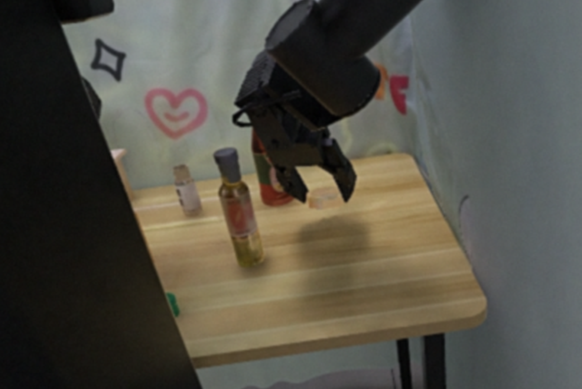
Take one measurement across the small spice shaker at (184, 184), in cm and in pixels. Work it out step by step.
True span ≈ 10.2 cm
Edge pixels: (178, 165), (195, 216)
Span in the image = √((195 − 178)² + (216 − 165)²) = 54 px
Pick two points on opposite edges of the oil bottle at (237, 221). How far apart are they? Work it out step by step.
True span ≈ 4.2 cm
Edge pixels: (227, 224), (255, 217)
Span in the image = √((255 − 227)² + (224 − 217)²) = 29 px
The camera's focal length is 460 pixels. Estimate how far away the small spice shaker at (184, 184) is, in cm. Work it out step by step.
Distance = focal length × true span ÷ span in the image = 460 × 10.2 ÷ 54 = 86.9 cm
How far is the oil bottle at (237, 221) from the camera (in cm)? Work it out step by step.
Distance = focal length × true span ÷ span in the image = 460 × 4.2 ÷ 29 = 66.6 cm
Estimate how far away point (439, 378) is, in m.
0.703
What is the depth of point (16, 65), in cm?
27.7
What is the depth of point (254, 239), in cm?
69.9
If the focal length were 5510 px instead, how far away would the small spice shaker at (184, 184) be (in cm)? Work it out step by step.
Distance = focal length × true span ÷ span in the image = 5510 × 10.2 ÷ 54 = 1040.8 cm
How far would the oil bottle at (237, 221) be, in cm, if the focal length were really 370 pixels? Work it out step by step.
Distance = focal length × true span ÷ span in the image = 370 × 4.2 ÷ 29 = 53.6 cm
